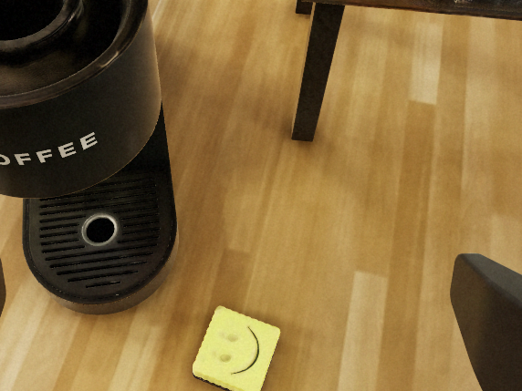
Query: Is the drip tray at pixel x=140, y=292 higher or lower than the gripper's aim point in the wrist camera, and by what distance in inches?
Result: down by 7.8
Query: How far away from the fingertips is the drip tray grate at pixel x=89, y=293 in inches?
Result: 14.0
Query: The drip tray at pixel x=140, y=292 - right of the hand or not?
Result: No.
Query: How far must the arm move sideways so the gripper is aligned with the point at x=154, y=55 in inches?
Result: left by 1.4
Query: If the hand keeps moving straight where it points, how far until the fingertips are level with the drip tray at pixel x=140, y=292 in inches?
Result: 11.2
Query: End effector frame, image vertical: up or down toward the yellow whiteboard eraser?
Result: down
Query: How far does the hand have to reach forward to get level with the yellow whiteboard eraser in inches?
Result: 9.8
